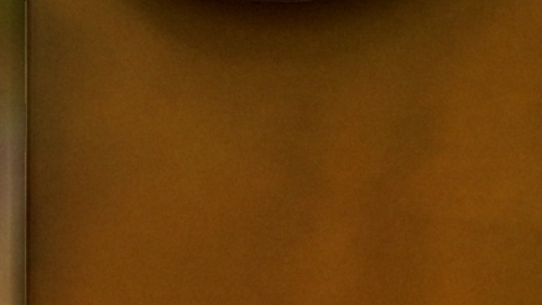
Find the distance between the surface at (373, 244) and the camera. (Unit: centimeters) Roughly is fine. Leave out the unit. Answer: 41
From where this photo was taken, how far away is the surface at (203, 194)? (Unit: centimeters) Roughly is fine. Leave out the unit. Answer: 41
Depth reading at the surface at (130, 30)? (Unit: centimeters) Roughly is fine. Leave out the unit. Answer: 42
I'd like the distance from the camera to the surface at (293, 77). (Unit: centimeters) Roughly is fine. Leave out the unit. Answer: 42
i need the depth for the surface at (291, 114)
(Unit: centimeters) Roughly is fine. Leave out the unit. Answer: 42
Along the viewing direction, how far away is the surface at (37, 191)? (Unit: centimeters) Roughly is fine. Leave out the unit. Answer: 41
